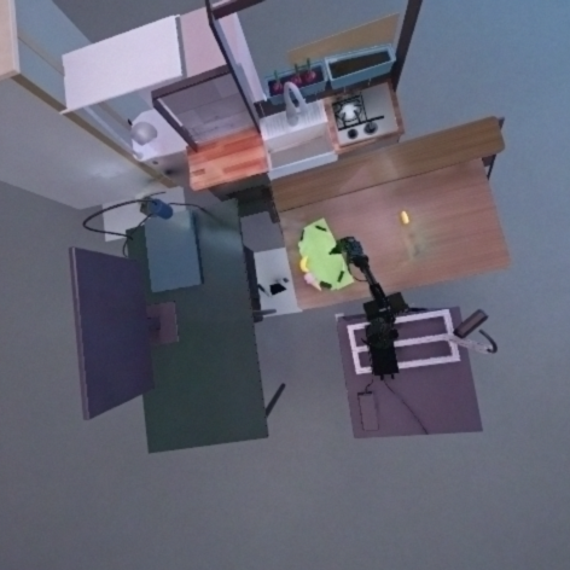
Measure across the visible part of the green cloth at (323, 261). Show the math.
Real span ≈ 28.9 cm
Edge pixels: (307, 226), (337, 289)
Apparent span = √((337 - 307)² + (289 - 226)²) = 70 px
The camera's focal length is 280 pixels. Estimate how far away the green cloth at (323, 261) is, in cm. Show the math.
Depth = focal length × real span / apparent span = 280 × 28.9 / 70 = 115.6 cm
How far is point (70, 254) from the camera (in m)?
0.904
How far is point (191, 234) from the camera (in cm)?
129.8
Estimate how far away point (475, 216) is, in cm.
102.7
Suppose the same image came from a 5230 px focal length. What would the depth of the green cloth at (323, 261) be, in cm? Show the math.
Depth = focal length × real span / apparent span = 5230 × 28.9 / 70 = 2159.2 cm
